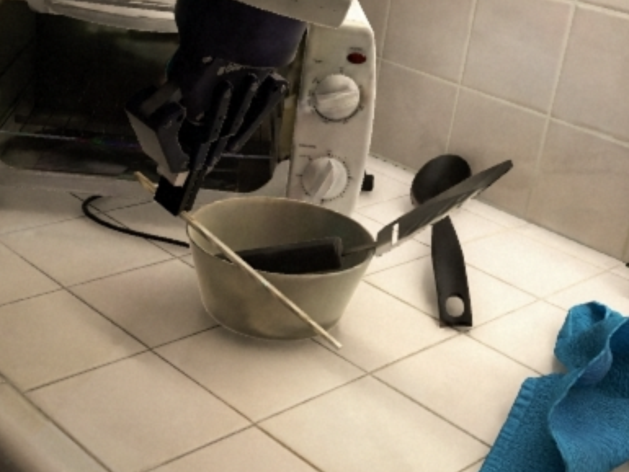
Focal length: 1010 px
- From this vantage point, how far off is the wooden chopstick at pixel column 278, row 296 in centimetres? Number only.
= 61.9
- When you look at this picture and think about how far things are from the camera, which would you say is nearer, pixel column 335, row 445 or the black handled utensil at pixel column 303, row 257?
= pixel column 335, row 445
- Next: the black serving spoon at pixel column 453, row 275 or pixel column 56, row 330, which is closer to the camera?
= pixel column 56, row 330
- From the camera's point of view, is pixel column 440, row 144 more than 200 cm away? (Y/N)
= N
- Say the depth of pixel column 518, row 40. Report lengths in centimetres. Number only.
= 101.2
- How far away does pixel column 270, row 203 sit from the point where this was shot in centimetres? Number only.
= 83.1
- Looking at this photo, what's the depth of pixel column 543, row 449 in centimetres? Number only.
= 65.4
